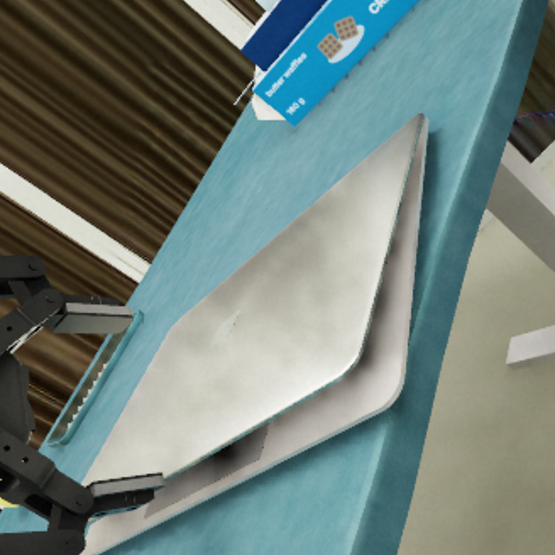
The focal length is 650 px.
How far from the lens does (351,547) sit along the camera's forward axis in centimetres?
22.2

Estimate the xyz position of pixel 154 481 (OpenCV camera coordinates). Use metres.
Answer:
(-0.059, 0.101, 0.320)

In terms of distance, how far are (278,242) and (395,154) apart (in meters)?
0.117

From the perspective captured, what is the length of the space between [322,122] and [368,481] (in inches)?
18.15

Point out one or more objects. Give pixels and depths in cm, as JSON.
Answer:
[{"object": "silver laptop", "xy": [278, 322], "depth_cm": 33.3}, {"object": "black smartphone", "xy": [105, 357], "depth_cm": 78.2}, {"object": "blue cookie box", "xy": [315, 63], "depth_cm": 67.4}]

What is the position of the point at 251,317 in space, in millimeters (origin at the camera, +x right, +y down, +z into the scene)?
(-14, 24, 381)

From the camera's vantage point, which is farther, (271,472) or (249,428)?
(271,472)

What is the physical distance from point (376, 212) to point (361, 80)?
0.324 metres

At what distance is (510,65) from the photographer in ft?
1.215

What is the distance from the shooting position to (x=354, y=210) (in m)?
0.354

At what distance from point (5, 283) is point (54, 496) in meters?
0.117

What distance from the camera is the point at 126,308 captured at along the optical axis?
0.360 metres

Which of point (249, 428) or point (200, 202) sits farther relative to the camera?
point (200, 202)

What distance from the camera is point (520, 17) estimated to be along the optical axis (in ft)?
1.287

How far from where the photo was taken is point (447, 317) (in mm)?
289

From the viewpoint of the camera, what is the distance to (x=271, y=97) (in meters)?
0.712

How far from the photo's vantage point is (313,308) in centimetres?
30.3

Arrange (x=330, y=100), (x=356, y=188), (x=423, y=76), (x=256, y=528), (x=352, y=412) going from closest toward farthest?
(x=352, y=412), (x=256, y=528), (x=356, y=188), (x=423, y=76), (x=330, y=100)
